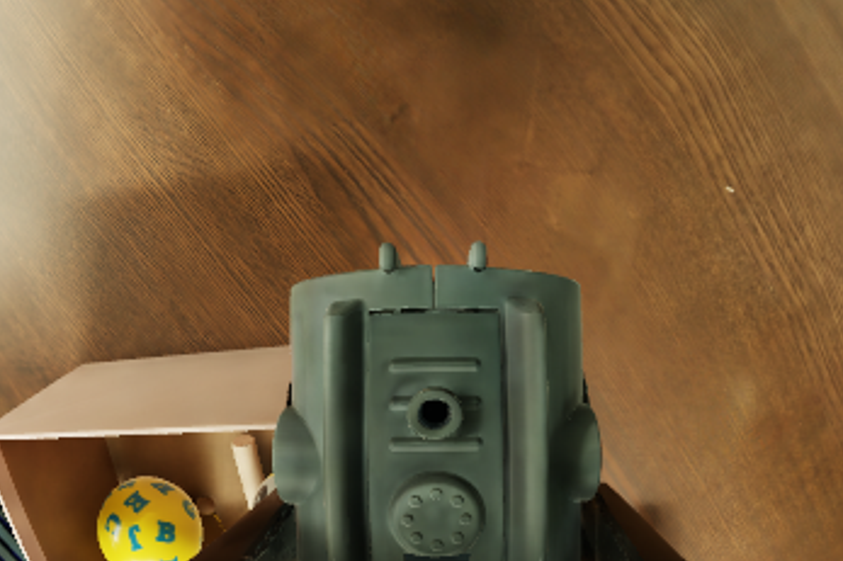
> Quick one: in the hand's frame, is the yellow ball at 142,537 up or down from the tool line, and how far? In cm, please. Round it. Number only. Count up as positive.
-14
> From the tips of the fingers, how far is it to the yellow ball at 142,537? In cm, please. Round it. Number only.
24
